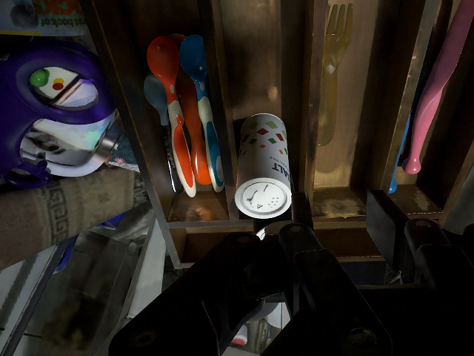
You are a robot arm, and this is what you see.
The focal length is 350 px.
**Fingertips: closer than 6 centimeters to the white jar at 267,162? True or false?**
false

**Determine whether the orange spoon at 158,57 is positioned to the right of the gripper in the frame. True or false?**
false

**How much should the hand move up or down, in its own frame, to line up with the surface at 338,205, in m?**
down by 0.070 meters

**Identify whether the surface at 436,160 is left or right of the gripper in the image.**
right

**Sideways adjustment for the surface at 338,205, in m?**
right by 0.035 meters

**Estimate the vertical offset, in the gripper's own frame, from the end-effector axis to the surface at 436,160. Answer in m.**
down by 0.028 meters

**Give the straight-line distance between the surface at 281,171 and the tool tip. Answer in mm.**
roughly 94 millimeters

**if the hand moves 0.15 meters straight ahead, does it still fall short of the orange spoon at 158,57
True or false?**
false

